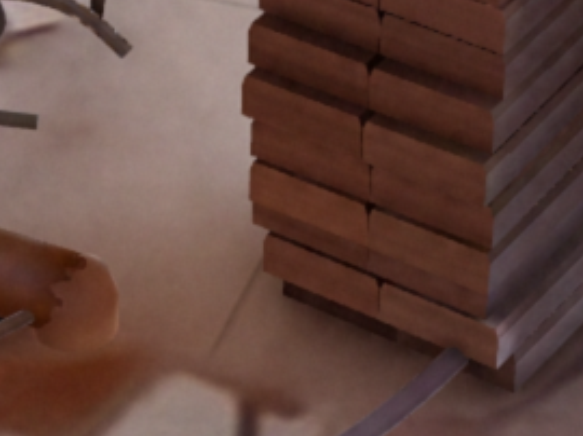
depth from camera for the spot at pixel (383, 70)
Measure in metres.
Roughly 1.50 meters.
Please report the distance between the lens and the spot at pixel (59, 344). Measure in metres.
That's 1.56 meters.
For the log: distance between the spot at pixel (307, 39) and the spot at pixel (268, 57) (metres)?
0.02 meters
So how far is the spot at pixel (383, 70) from the spot at pixel (59, 344) (metres)?
Around 0.17 meters.
Could you estimate how far the spot at pixel (378, 277) is from the camera (metres)?
About 1.55 meters.
Depth to the spot at pixel (268, 57), please. Measure in metres.
Somewhere near 1.53 meters.
So how far away from us is the spot at pixel (365, 42) in this picture (metres)?
Looks like 1.51 meters.
